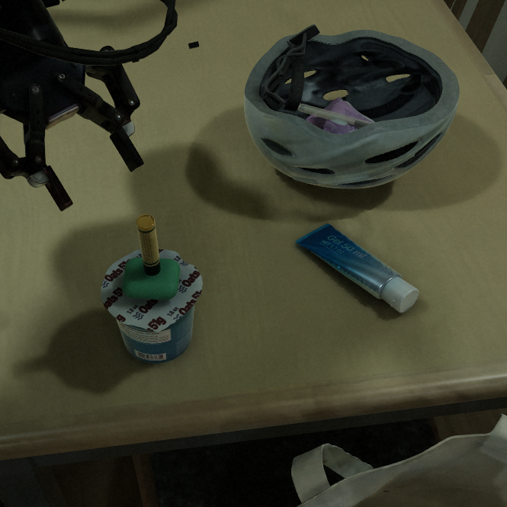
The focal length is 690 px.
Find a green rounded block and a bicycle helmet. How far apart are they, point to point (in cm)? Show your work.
Green rounded block: pixel (142, 288), depth ≈ 63.2 cm
Bicycle helmet: pixel (270, 101), depth ≈ 80.1 cm
Gap in the image plane ≈ 25.4 cm
Depth gap = 80.1 − 63.2 = 16.9 cm
Straight-line distance = √(gap in the image plane² + depth gap²) = √(25.4² + 16.9²) = 30.5 cm
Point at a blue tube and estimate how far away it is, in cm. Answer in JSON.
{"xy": [325, 243], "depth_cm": 78.6}
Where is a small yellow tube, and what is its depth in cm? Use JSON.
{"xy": [148, 255], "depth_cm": 61.3}
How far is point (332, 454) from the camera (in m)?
0.643
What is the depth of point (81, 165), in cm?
90.3
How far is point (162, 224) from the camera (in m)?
0.830
